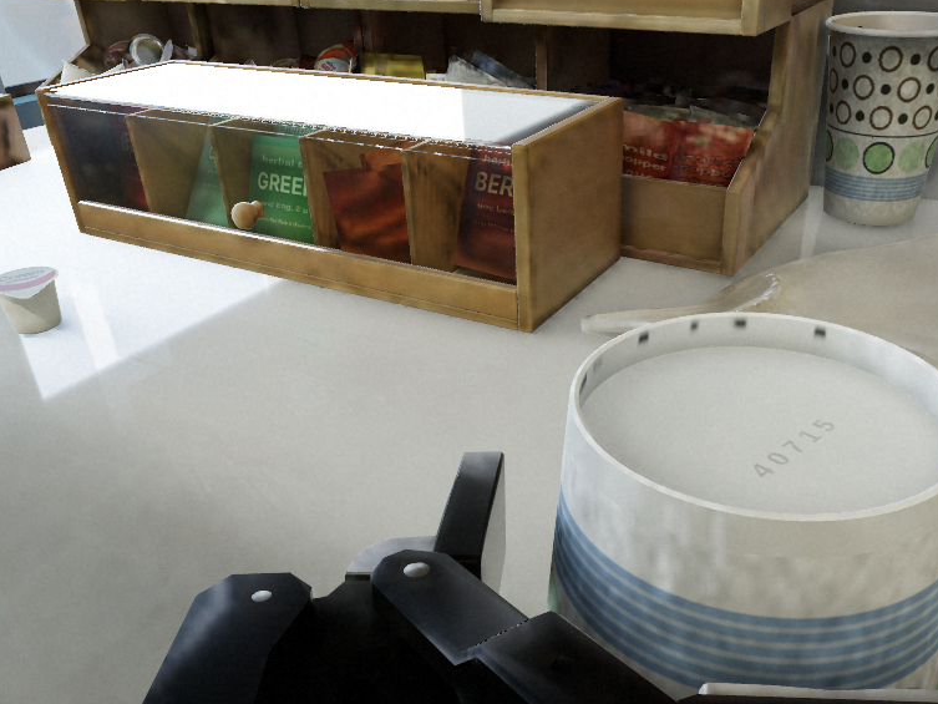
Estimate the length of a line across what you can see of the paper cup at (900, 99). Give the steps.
True span: about 13.8 cm
Edge pixels: (899, 224), (902, 11)
Span in the image = sqrt((902 - 899)^2 + (224 - 11)^2) = 213 px
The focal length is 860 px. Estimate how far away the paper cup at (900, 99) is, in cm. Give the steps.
Distance = focal length * true span / span in the image = 860 * 13.8 / 213 = 55.7 cm
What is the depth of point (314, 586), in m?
0.29
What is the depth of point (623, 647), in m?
0.13
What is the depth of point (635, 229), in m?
0.52
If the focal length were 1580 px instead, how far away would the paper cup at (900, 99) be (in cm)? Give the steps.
Distance = focal length * true span / span in the image = 1580 * 13.8 / 213 = 102.4 cm
